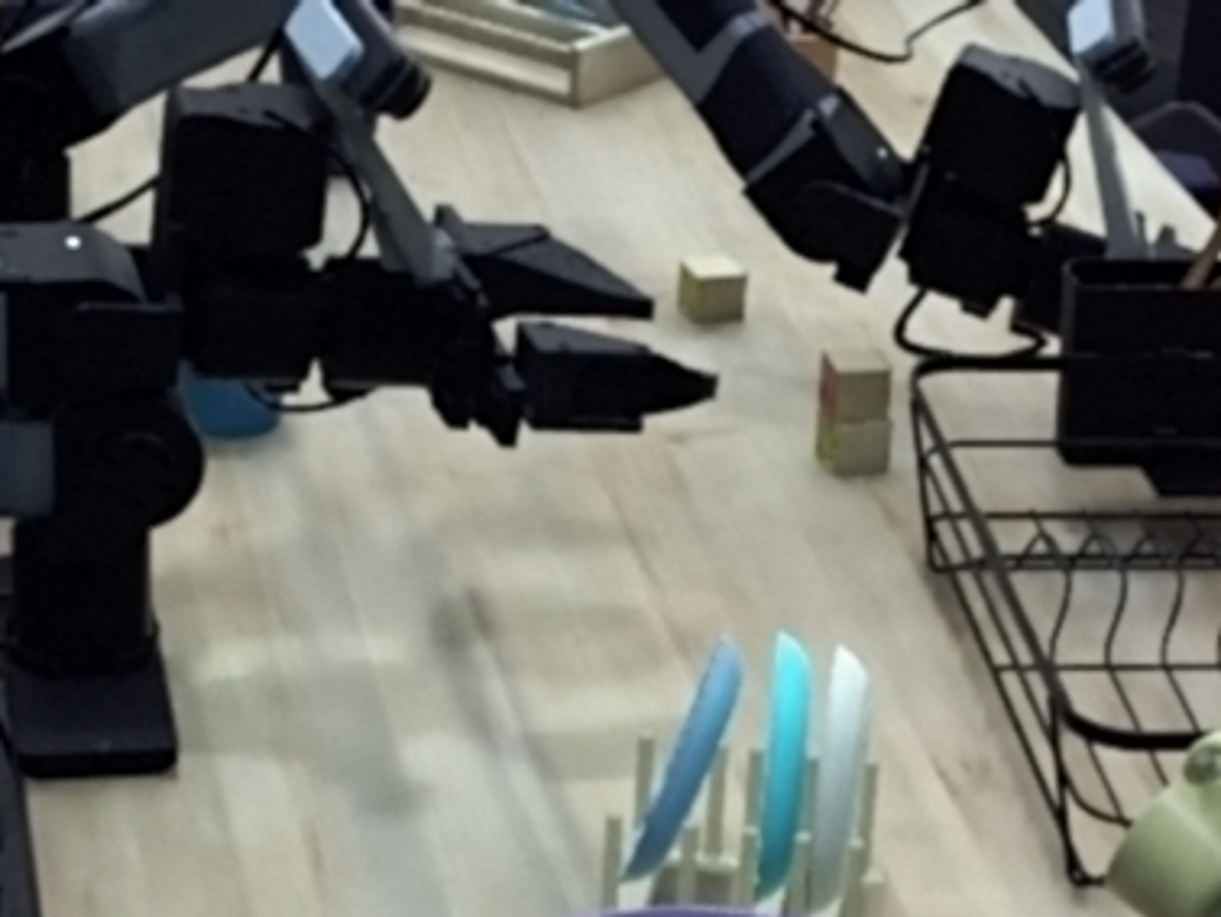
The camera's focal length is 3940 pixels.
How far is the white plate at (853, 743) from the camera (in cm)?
158.2
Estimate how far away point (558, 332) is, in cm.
170.3
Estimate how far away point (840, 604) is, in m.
1.907
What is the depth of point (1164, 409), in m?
1.962
